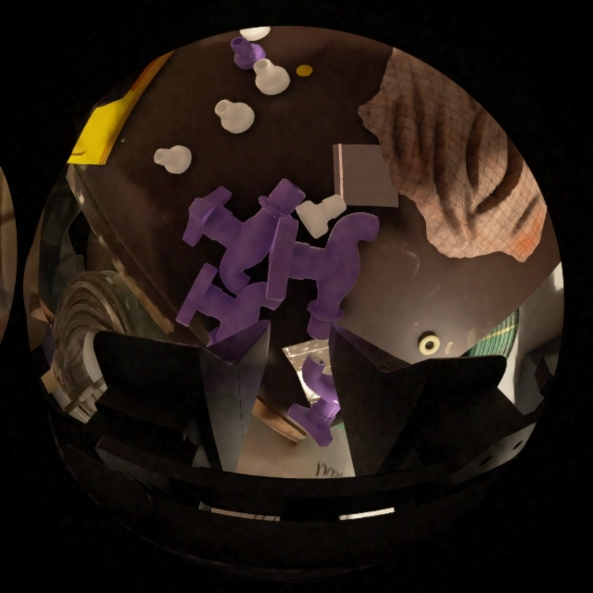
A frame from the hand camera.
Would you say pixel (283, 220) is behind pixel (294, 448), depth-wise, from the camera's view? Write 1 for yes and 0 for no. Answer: 0
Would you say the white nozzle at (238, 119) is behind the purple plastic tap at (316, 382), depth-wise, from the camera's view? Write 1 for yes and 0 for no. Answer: 0
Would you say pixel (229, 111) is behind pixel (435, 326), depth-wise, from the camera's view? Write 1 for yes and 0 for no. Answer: 0
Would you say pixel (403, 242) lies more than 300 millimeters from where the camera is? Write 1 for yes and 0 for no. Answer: 0
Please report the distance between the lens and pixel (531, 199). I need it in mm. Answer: 101
